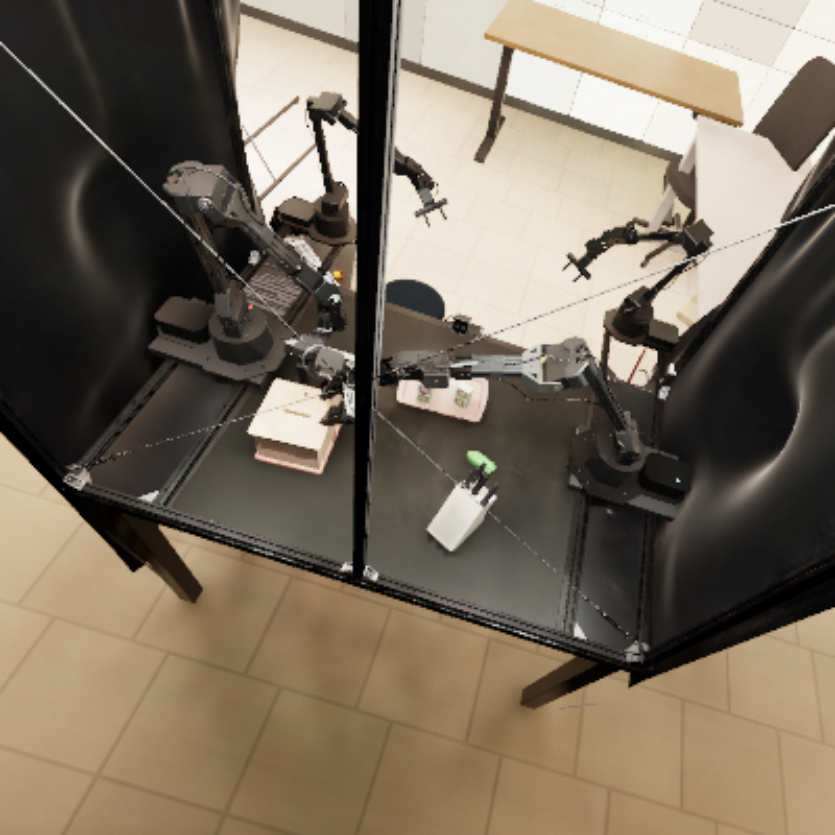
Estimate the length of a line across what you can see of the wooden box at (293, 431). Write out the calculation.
Physical span: about 18.2 cm
Opposite edges: (285, 467), (305, 386)
Span in pixels = sqrt((305 - 285)^2 + (467 - 386)^2) = 83 px
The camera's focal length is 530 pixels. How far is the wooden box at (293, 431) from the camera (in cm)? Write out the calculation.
Distance from the camera = focal length * physical span / span in pixels = 530 * 18.2 / 83 = 116.2 cm
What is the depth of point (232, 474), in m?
1.128
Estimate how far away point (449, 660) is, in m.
1.717
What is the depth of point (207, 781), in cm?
142.0
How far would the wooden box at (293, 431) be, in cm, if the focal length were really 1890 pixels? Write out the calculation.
Distance from the camera = focal length * physical span / span in pixels = 1890 * 18.2 / 83 = 414.4 cm
